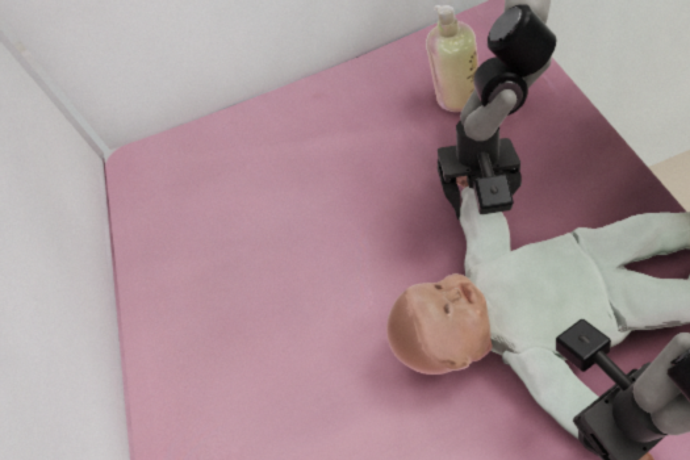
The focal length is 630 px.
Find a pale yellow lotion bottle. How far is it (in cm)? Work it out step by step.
Location: (450, 59)
Edges: (429, 60), (476, 54)
Span in the image = sqrt((476 - 429)^2 + (60 - 54)^2) = 47 px
True span: about 7.6 cm
Distance = focal length * true span / span in the image = 630 * 7.6 / 47 = 101.9 cm
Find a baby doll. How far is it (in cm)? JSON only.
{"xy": [506, 318], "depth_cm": 77.6}
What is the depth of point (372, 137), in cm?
109.6
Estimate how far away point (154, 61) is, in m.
1.109
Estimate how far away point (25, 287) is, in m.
0.779
